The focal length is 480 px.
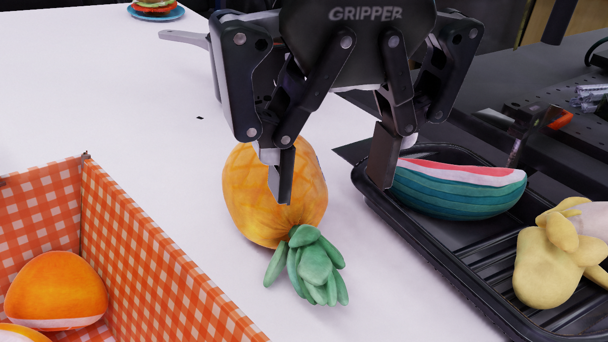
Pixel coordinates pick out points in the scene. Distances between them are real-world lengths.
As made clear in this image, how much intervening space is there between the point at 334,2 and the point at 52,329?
0.23 m

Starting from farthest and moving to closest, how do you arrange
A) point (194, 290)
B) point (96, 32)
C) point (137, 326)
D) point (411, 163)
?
point (96, 32)
point (411, 163)
point (137, 326)
point (194, 290)

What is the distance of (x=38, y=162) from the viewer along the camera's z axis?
45.1cm

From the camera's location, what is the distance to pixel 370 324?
1.096 feet

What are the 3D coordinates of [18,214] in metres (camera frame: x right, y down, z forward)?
(-0.166, 0.025, 0.280)

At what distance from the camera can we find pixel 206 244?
383mm

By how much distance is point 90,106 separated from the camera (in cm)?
55.5

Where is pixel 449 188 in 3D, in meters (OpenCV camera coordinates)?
(0.123, 0.015, 0.407)

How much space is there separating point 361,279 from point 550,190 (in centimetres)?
188.5

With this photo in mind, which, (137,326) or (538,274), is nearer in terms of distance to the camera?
(137,326)

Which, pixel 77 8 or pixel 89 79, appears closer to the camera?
pixel 89 79

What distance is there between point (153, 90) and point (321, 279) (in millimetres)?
405

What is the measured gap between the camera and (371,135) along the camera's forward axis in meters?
0.57

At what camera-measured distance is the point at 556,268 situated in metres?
0.34

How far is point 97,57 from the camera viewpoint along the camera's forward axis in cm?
67.6

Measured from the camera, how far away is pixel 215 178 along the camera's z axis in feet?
1.51

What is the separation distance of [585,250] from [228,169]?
26.7cm

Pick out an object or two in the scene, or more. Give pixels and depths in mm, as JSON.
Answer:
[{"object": "plush orange", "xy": [42, 291], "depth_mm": 260}, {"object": "watermelon plush toy", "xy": [437, 185], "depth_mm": 409}, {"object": "yellow plush banana", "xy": [563, 257], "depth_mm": 346}]
